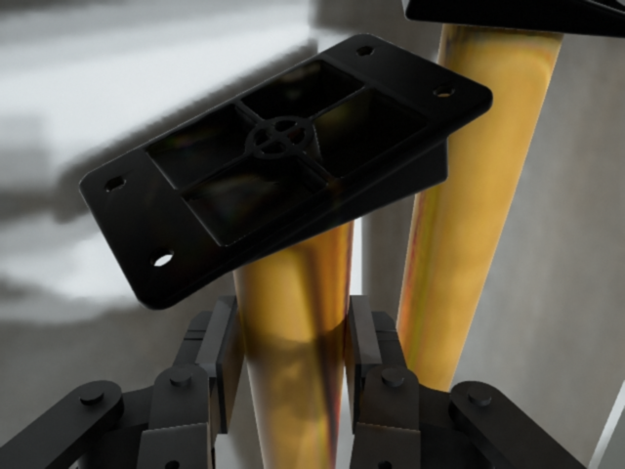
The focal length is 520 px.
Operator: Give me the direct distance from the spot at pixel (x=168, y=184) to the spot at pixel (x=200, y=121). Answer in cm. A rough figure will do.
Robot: 2
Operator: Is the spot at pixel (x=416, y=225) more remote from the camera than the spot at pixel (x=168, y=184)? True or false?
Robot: true
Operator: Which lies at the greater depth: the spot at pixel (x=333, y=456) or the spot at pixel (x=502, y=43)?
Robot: spot at pixel (x=333, y=456)
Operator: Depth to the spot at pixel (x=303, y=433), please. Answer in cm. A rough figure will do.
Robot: 17
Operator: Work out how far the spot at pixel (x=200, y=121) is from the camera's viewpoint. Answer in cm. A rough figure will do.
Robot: 13
